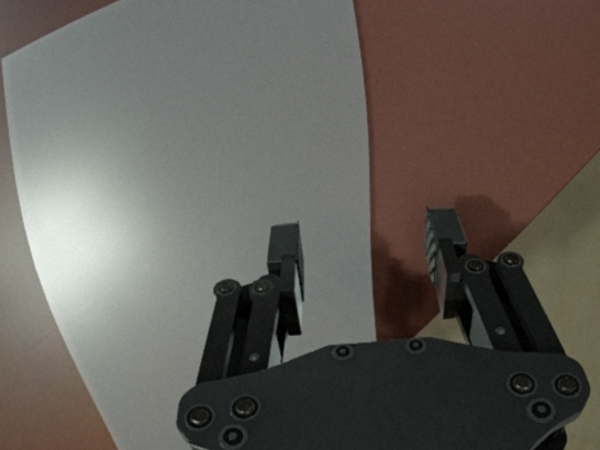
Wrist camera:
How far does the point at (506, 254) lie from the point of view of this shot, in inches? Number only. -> 5.9
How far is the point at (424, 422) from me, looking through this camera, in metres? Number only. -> 0.111
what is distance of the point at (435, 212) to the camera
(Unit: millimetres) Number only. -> 168
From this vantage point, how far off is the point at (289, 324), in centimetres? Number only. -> 15.9
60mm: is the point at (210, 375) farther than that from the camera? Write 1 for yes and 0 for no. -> 1
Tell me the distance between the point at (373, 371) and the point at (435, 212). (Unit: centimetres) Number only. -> 6.2
